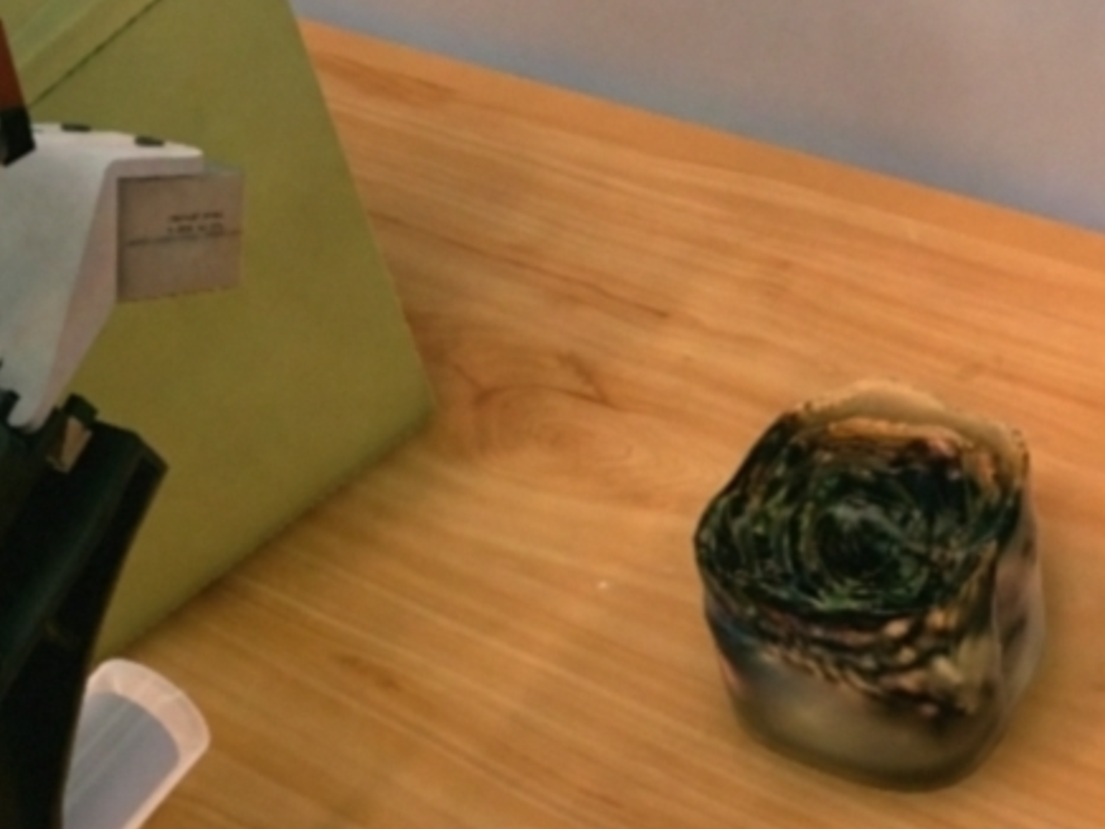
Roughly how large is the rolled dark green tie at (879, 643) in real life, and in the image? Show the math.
Real span ≈ 10.7 cm
Edges: (847, 385), (898, 793)
Span in the image = √((898 − 847)² + (793 − 385)²) = 411 px
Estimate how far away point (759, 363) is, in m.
0.633
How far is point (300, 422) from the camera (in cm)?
59.7
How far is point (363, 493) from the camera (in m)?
0.617
